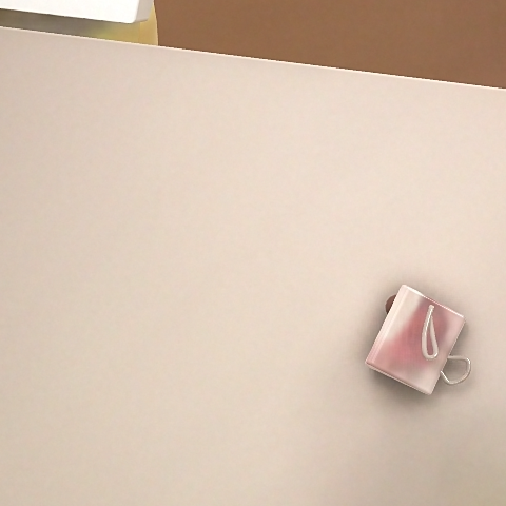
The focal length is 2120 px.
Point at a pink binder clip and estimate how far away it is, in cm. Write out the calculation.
Pixel: (406, 341)
Endpoints: (382, 323), (471, 365)
Apparent size = √((471 − 382)² + (365 − 323)²) = 98 px
Real size ≈ 3.8 cm
Distance = focal length × real size / apparent size = 2120 × 3.8 / 98 = 82.2 cm
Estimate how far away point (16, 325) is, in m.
0.784
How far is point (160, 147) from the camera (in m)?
0.793
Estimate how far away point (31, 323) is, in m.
0.784
